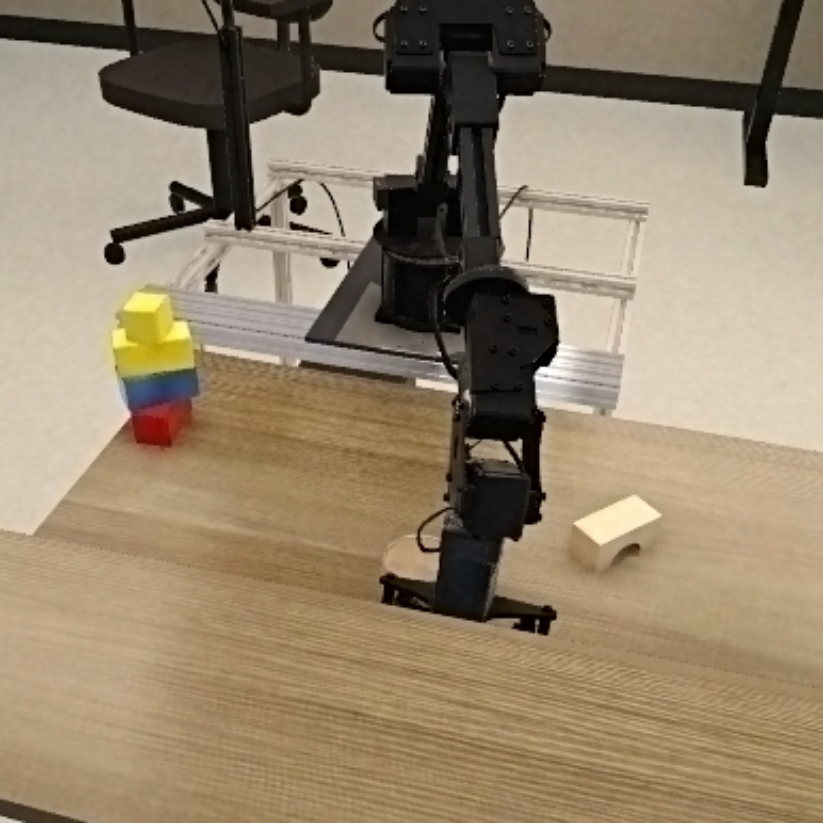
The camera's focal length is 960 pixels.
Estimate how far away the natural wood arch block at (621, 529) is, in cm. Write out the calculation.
Real size ~ 7.0 cm
Opposite edges: (570, 554), (658, 512)
Size in pixels = sqrt((658 - 570)**2 + (554 - 512)**2) = 98 px
Depth = focal length * real size / size in pixels = 960 * 7.0 / 98 = 68.6 cm
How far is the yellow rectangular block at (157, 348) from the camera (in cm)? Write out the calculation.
Real size ~ 6.1 cm
Opposite edges: (113, 354), (191, 344)
Size in pixels = sqrt((191 - 113)**2 + (354 - 344)**2) = 79 px
Depth = focal length * real size / size in pixels = 960 * 6.1 / 79 = 74.1 cm
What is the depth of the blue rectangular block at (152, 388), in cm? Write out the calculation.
Real size ~ 6.3 cm
Opposite edges: (121, 394), (198, 381)
Size in pixels = sqrt((198 - 121)**2 + (394 - 381)**2) = 78 px
Depth = focal length * real size / size in pixels = 960 * 6.3 / 78 = 77.5 cm
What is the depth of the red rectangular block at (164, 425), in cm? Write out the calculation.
Real size ~ 4.7 cm
Opposite edges: (134, 433), (185, 420)
Size in pixels = sqrt((185 - 134)**2 + (433 - 420)**2) = 53 px
Depth = focal length * real size / size in pixels = 960 * 4.7 / 53 = 85.1 cm
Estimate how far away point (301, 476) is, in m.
0.774
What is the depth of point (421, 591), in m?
0.542
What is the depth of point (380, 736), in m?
0.425
